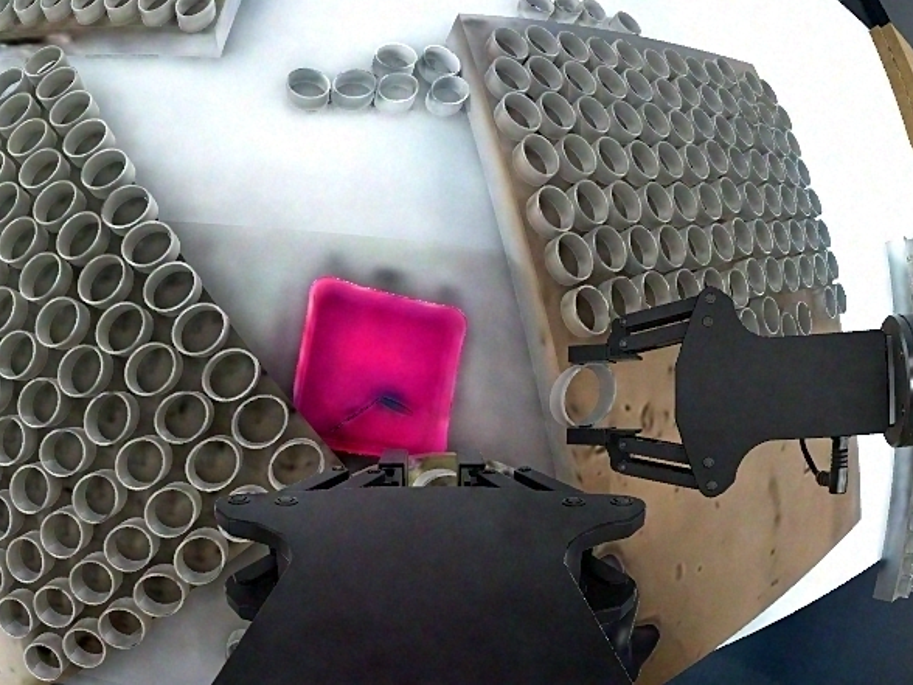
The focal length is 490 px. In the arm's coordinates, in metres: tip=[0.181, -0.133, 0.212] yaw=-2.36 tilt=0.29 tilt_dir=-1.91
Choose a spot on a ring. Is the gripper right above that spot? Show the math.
Ring: at (595, 300)
Spot straight below the gripper: (368, 437)
Offset right in the picture ≈ 0.149 m
Offset up in the picture ≈ 0.090 m
Picture right, in the arm's axes = (cos(yaw), sin(yaw)) = (cos(-2.36), sin(-2.36)) = (-0.710, -0.704)
Picture up, in the arm's axes = (-sin(yaw), cos(yaw)) = (0.704, -0.710)
Move = offset right × picture right + offset up × picture up = 0.149 × (-0.710, -0.704) + 0.090 × (0.704, -0.710) = (-0.042, -0.169) m
New position = tip + move = (0.181, -0.133) + (-0.042, -0.169) = (0.139, -0.302) m
Length of the move = √((-0.042)² + (-0.169)²) = 0.174 m
Lined up (within 0.02 m)? 0.174 ≥ 0.02, so no
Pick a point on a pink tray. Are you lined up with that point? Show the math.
Pink tray: at (351, 331)
Spot straight below the gripper: (368, 437)
Offset right in the picture ≈ -0.012 m
Offset up in the picture ≈ 0.070 m
Picture right, in the arm's axes = (cos(yaw), sin(yaw)) = (cos(-2.36), sin(-2.36)) = (-0.710, -0.704)
Picture up, in the arm's axes = (-sin(yaw), cos(yaw)) = (0.704, -0.710)
Move = offset right × picture right + offset up × picture up = -0.012 × (-0.710, -0.704) + 0.070 × (0.704, -0.710) = (0.058, -0.041) m
New position = tip + move = (0.181, -0.133) + (0.058, -0.041) = (0.239, -0.174) m
Length of the move = √(0.058² + (-0.041)²) = 0.071 m
Lined up (within 0.02 m)? 0.071 ≥ 0.02, so no
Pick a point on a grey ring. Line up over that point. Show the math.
Grey ring: at (604, 379)
Spot straight below the gripper: (368, 437)
Offset right in the picture ≈ 0.105 m
Offset up in the picture ≈ 0.033 m
Picture right, in the arm's axes = (cos(yaw), sin(yaw)) = (cos(-2.36), sin(-2.36)) = (-0.710, -0.704)
Picture up, in the arm's axes = (-sin(yaw), cos(yaw)) = (0.704, -0.710)
Move = offset right × picture right + offset up × picture up = 0.105 × (-0.710, -0.704) + 0.033 × (0.704, -0.710) = (-0.051, -0.097) m
New position = tip + move = (0.181, -0.133) + (-0.051, -0.097) = (0.130, -0.230) m
Length of the move = √((-0.051)² + (-0.097)²) = 0.110 m
Lined up before the move (within 0.02 m)? 0.110 ≥ 0.02, so no
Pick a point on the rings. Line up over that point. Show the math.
Rings: at (59, 106)
Spot straight below the gripper: (368, 437)
Offset right in the picture ≈ -0.235 m
Offset up in the picture ≈ 0.211 m
Picture right, in the arm's axes = (cos(yaw), sin(yaw)) = (cos(-2.36), sin(-2.36)) = (-0.710, -0.704)
Picture up, in the arm's axes = (-sin(yaw), cos(yaw)) = (0.704, -0.710)
Move = offset right × picture right + offset up × picture up = -0.235 × (-0.710, -0.704) + 0.211 × (0.704, -0.710) = (0.315, 0.016) m
New position = tip + move = (0.181, -0.133) + (0.315, 0.016) = (0.496, -0.117) m
Length of the move = √(0.315² + 0.016²) = 0.315 m
Lined up before the move (within 0.02 m)? 0.315 ≥ 0.02, so no
